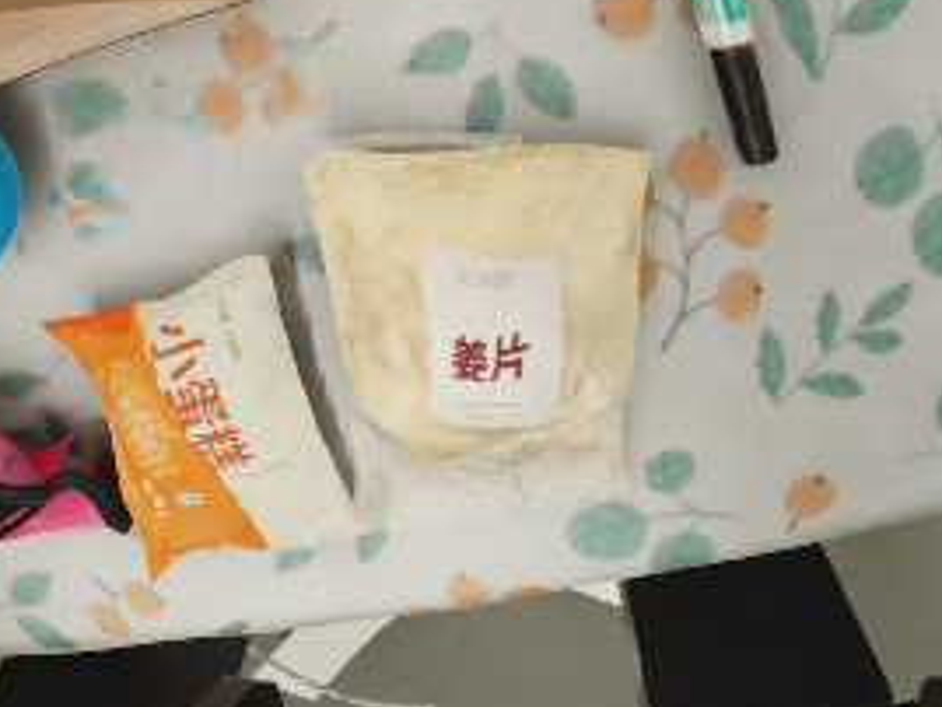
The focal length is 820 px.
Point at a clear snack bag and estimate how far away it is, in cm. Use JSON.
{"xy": [425, 267], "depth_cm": 24.9}
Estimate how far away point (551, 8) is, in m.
0.246
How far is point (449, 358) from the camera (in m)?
0.263
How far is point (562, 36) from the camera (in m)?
0.251
